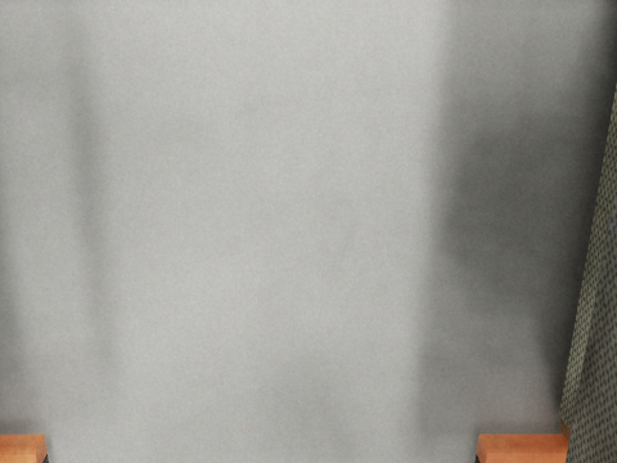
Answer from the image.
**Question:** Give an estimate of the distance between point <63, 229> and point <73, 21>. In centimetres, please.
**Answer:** 10.6 cm

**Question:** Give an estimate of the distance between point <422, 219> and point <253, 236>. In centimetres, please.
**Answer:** 9.0 cm

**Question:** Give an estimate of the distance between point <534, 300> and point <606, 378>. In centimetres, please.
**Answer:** 11.1 cm

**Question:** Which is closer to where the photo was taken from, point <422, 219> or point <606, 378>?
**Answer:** point <606, 378>

